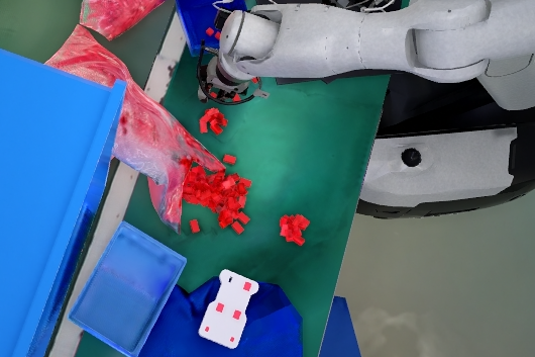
Measure the small red blocks near (230, 206) to the small blue bin near (147, 283), straight line. No need to be exact.
That's roughly 0.2 metres.

How long is the small blue bin near (147, 283) physically? No need to be exact.
I'd say 0.2 metres.

Depth to the small blue bin near (147, 283), please. No need to be exact.
The depth is 1.5 metres.

